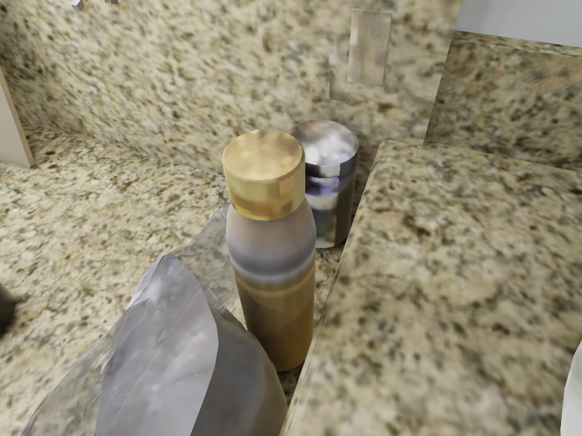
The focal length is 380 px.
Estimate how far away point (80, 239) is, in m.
0.427
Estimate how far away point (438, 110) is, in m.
0.346
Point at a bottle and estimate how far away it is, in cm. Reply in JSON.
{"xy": [272, 315], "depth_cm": 25.3}
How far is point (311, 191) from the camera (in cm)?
35.4
